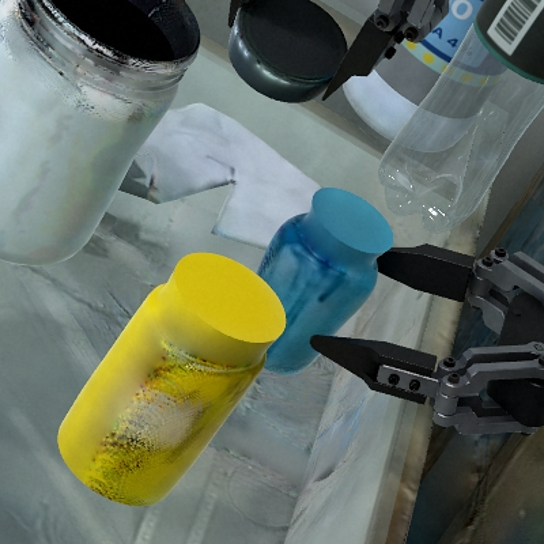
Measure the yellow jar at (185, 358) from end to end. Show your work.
Actual size ≈ 11.9 cm
Edge pixels: (92, 490), (250, 269)
Size in pixels = √((250 - 92)² + (490 - 269)²) = 272 px
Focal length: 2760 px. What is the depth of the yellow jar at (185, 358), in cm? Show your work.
Depth = focal length × actual size / size in pixels = 2760 × 11.9 / 272 = 120.8 cm
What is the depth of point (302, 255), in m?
1.309
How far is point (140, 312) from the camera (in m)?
1.182
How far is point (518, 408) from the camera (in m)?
1.294
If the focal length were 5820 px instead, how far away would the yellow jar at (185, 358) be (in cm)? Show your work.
Depth = focal length × actual size / size in pixels = 5820 × 11.9 / 272 = 254.6 cm
